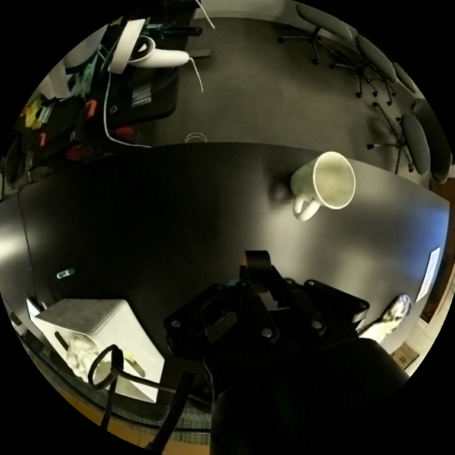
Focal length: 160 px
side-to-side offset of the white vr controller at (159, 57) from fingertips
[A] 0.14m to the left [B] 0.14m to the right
[A] 0.14m to the left

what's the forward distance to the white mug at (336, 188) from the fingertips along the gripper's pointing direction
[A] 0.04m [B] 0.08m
[B] 0.08m

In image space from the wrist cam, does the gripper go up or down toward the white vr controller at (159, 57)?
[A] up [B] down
[A] up

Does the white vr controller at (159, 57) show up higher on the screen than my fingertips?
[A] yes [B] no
[A] yes

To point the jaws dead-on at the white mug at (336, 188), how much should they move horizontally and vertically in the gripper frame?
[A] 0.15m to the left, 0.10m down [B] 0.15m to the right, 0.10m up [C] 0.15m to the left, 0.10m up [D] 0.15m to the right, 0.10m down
[B] 0.15m to the right, 0.10m up

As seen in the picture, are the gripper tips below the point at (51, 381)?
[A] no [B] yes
[A] no

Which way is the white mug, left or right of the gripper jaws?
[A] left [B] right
[B] right

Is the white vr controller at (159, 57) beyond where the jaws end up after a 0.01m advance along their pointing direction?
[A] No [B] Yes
[B] Yes

